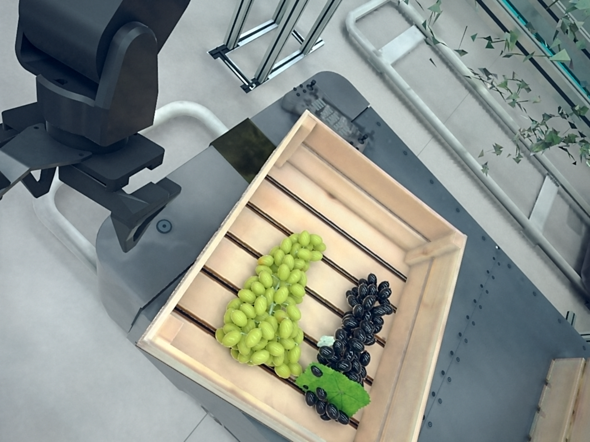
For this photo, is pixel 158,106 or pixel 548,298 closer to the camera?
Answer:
pixel 158,106
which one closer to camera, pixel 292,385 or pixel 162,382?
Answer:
pixel 292,385
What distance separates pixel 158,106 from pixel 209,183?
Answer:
682 mm
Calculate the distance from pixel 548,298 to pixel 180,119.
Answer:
1775 mm
